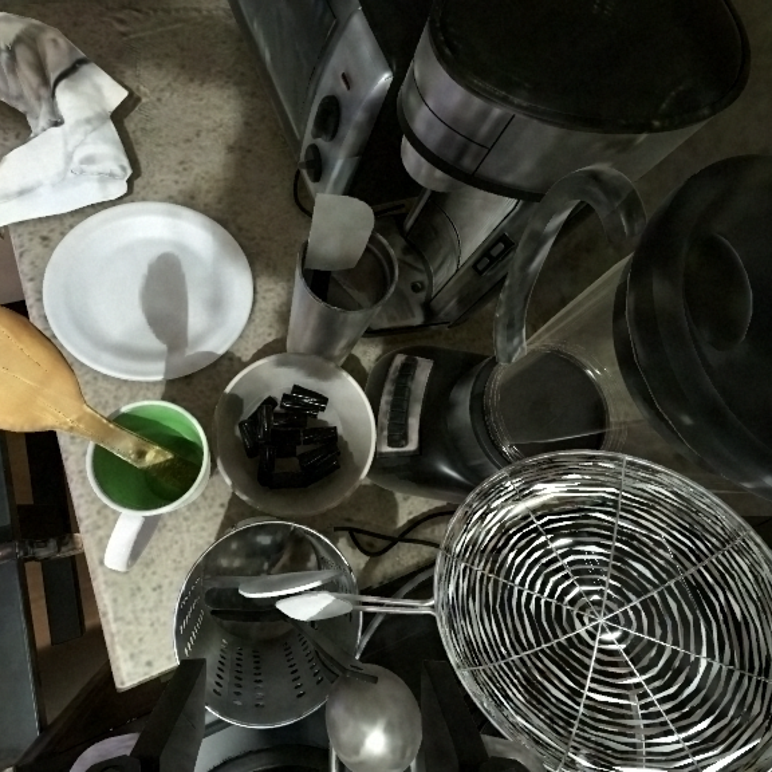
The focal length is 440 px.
Query: is it lined up with the white bowl @ <342, 394> within 5cm or not
Result: No
Query: is the gripper right of the wooden spatula @ <32, 373>
Result: Yes
Query: How much approach distance remains between the fingertips and the black handled utensil @ <329, 652>? [centimeters] Tell me briefly.
Result: It's 11.7cm.
Query: Self-check: in my camera frame, up or down to aim at the wooden spatula @ <32, 373>? Tell me briefly.
Result: Move up in the image.
Query: Alignment to the white spatula @ <350, 225>, two components please: lateral and vertical. [centimeters] Tell me briefly.
Result: Slide 2.2cm to the right and 21.4cm up.
Query: how far ahead of the gripper tips is the white bowl @ <342, 394> along its axis
[centimeters] Tell me briefly.
Result: Still 32.6cm.
Query: Sideways, where's the black handled utensil @ <329, 652> compared to the fingertips? [centimeters] Tell me briefly.
Result: I'd say 0.5cm to the right.
